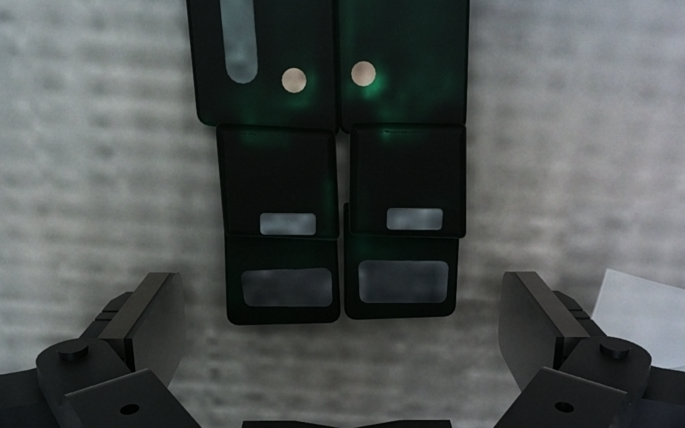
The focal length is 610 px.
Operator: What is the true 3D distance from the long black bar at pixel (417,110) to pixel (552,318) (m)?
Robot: 0.053 meters
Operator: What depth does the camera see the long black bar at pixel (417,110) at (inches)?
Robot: 5.5 inches
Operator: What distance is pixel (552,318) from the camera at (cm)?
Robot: 12.3 centimeters
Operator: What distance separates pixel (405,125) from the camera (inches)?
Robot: 5.5 inches
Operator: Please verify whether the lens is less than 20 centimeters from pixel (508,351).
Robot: Yes
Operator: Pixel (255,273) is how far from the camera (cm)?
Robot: 15.2 centimeters
